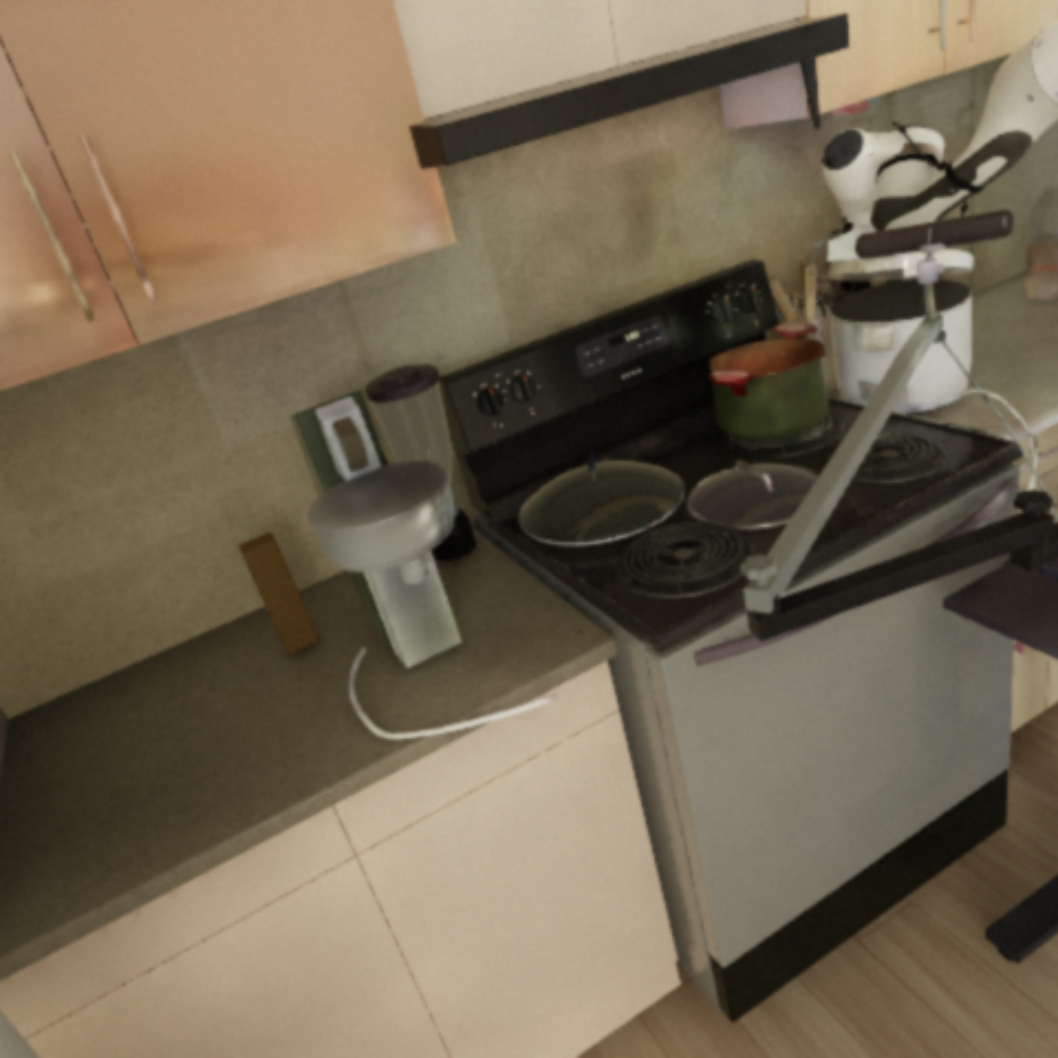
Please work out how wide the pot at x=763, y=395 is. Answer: Around 0.21 m across.
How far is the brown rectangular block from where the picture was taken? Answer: Somewhere near 1.45 m.
